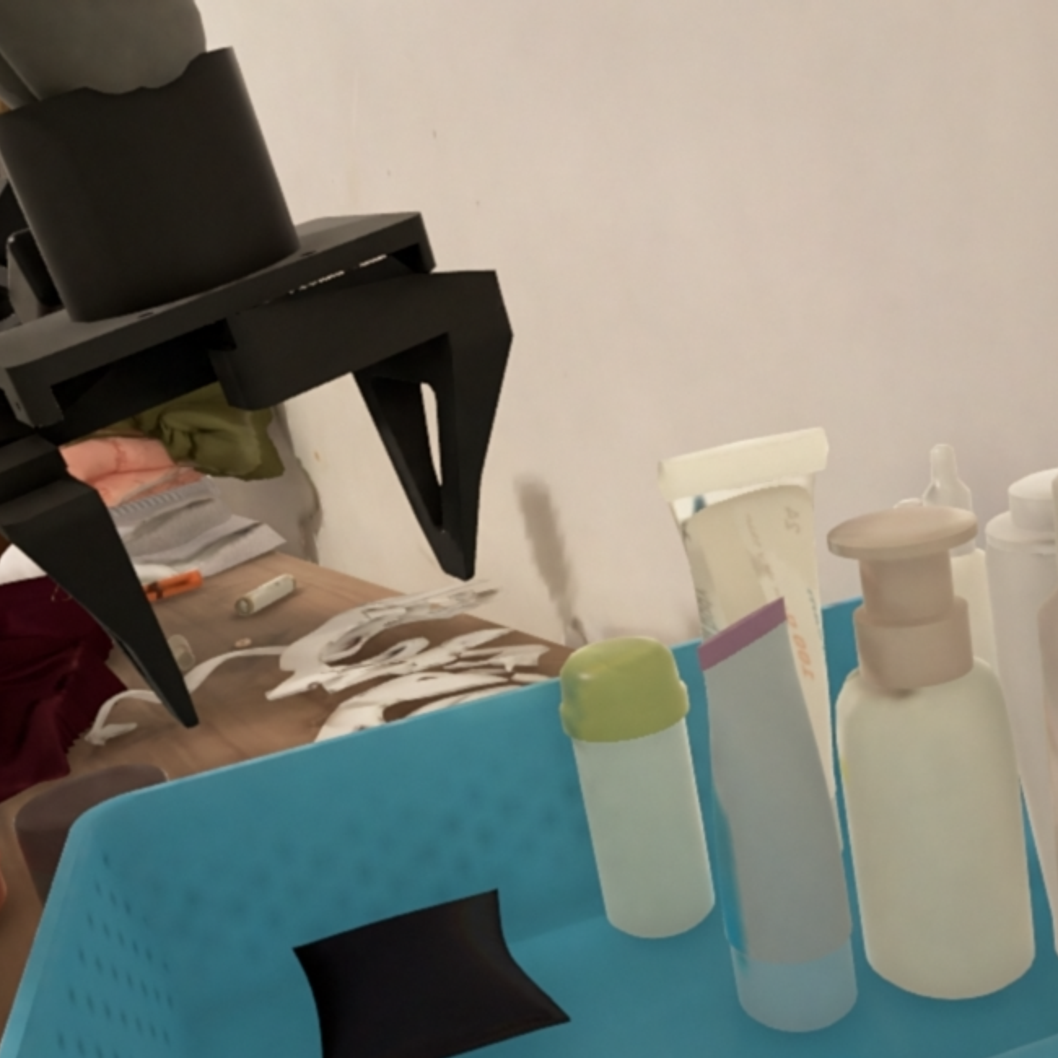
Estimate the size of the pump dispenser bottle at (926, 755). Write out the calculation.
True size ≈ 13.0 cm
Edges: (894, 508), (959, 999)
Size in the image = √((959 − 894)² + (999 − 508)²) = 495 px
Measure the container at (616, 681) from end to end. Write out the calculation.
True size ≈ 9.4 cm
Edges: (612, 638), (662, 937)
Size in the image = √((662 − 612)² + (937 − 638)²) = 303 px
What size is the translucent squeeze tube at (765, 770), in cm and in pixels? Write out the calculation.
True size ≈ 11.1 cm
Edges: (743, 617), (803, 1031)
Size in the image = √((803 − 743)² + (1031 − 617)²) = 418 px
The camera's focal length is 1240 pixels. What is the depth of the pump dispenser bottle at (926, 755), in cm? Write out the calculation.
Distance from the camera = focal length × true size / size in the image = 1240 × 13.0 / 495 = 32.6 cm
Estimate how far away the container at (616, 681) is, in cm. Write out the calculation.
Distance from the camera = focal length × true size / size in the image = 1240 × 9.4 / 303 = 38.5 cm
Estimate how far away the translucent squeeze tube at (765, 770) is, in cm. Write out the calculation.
Distance from the camera = focal length × true size / size in the image = 1240 × 11.1 / 418 = 32.9 cm
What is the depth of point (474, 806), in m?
0.403
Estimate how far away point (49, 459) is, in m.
0.277
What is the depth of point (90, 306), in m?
0.275
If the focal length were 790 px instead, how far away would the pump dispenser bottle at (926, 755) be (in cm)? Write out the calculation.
Distance from the camera = focal length × true size / size in the image = 790 × 13.0 / 495 = 20.7 cm
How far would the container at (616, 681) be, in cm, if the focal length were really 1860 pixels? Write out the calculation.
Distance from the camera = focal length × true size / size in the image = 1860 × 9.4 / 303 = 57.7 cm
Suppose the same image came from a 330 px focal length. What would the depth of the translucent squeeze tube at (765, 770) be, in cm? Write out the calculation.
Distance from the camera = focal length × true size / size in the image = 330 × 11.1 / 418 = 8.8 cm
